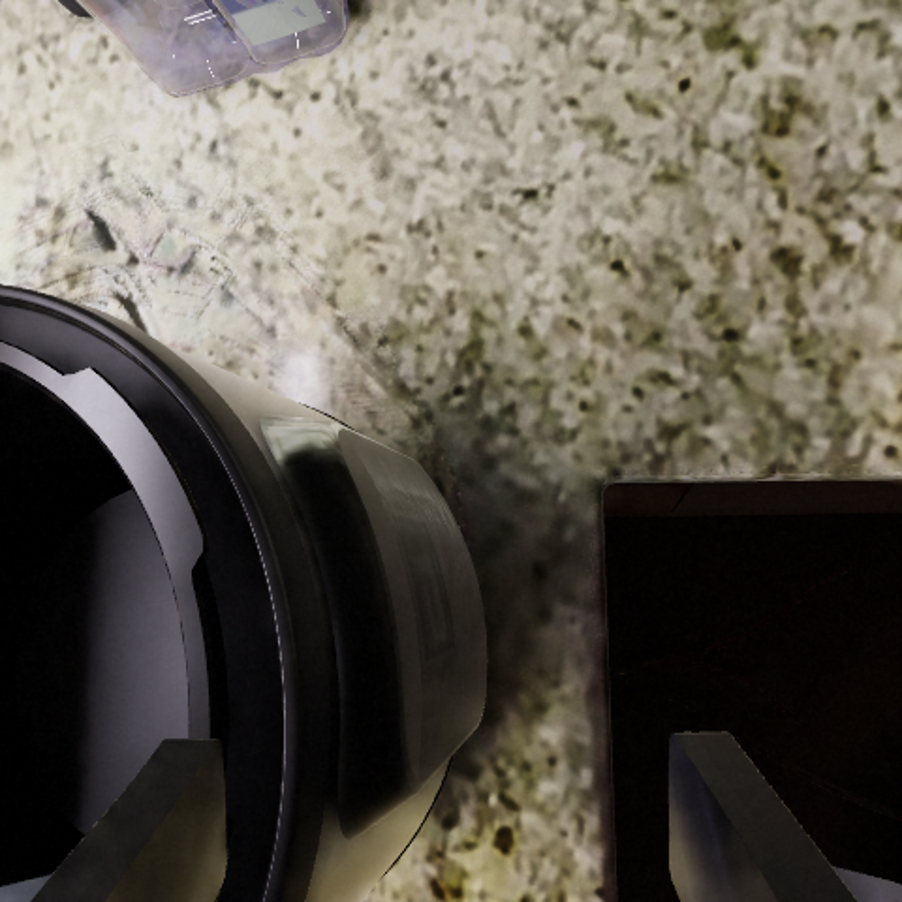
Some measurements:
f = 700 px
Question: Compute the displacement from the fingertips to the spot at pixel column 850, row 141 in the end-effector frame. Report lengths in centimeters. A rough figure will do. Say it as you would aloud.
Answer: nineteen centimetres right, then seventeen centimetres up, then twenty-five centimetres forward

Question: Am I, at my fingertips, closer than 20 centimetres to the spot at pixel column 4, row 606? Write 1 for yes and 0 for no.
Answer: 0

